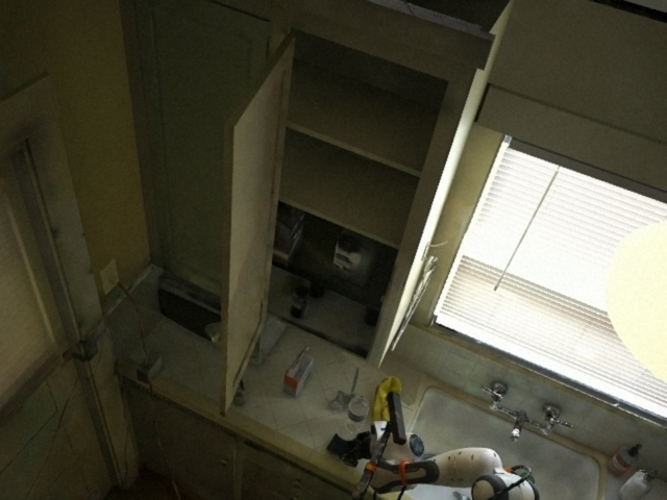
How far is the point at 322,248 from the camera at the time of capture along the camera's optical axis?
6.670ft

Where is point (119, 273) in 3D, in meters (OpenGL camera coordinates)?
(-0.731, -0.080, -2.057)

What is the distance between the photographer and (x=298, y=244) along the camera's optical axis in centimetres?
197.3

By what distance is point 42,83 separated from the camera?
1383mm

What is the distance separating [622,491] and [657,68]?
153.4 centimetres

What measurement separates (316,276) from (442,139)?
0.715m

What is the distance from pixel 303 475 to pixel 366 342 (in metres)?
0.562

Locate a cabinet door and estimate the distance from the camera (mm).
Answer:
(243, 232), 1429 mm

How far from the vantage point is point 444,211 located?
1.932 metres

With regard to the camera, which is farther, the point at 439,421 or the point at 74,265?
the point at 439,421

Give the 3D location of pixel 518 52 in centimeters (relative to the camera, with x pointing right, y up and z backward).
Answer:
(47.0, 50.2, -153.0)

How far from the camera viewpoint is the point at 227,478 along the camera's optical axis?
253.0 cm

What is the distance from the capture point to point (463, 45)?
120.9 cm

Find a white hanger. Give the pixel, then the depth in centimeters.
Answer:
(423, 278), 184.8 centimeters

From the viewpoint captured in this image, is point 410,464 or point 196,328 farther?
point 196,328

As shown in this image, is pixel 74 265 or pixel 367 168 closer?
pixel 74 265

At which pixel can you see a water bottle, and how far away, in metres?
[355,422], 2.180 metres

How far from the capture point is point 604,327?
1.950 m

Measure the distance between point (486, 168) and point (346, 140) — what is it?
0.470m

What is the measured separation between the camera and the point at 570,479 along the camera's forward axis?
2391mm
